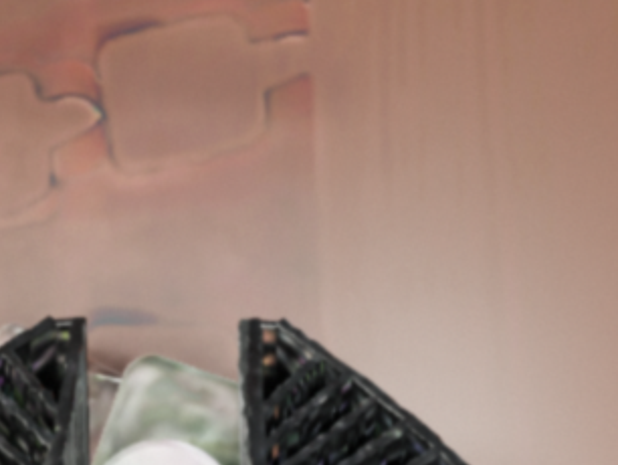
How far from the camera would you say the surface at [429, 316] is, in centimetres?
It's 31.0 cm away.
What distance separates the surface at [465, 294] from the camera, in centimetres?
The camera is 31.2 cm from the surface at [465, 294].
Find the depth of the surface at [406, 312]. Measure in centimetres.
About 30.9 cm from the camera.
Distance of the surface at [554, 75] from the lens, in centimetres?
Roughly 32.4 cm from the viewpoint.
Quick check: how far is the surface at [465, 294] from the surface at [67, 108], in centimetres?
Around 11.1 cm, point to point.
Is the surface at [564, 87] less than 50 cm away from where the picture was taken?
Yep
